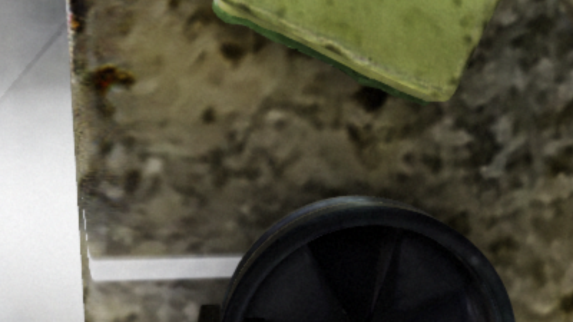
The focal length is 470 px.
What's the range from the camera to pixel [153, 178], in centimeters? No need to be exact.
15
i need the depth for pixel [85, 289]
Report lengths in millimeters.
153
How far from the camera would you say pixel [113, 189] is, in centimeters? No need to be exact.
15
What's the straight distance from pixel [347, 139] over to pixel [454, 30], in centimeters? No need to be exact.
4
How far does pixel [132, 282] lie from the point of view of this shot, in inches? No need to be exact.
6
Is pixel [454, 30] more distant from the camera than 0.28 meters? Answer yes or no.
no
